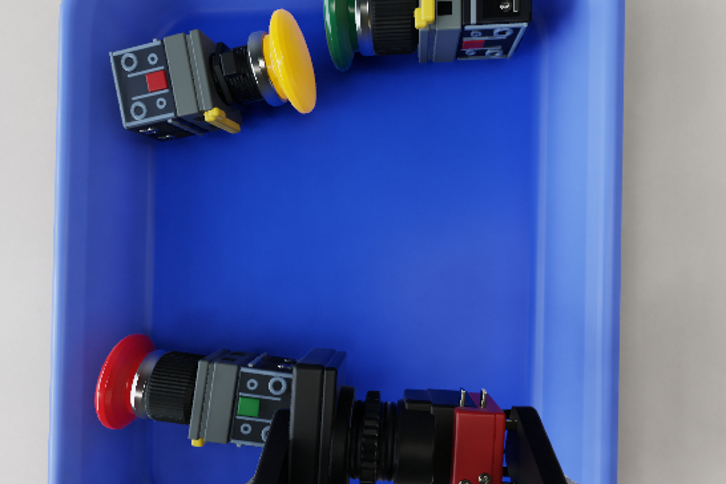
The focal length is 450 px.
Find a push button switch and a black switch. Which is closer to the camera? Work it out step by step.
Push button switch: at (238, 384), depth ~ 17.6 cm
Black switch: at (443, 464), depth ~ 12.2 cm
Comparison: 12.2 < 17.6
Answer: black switch
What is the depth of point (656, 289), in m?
0.193
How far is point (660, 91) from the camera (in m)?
0.193
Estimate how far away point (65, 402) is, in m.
0.180
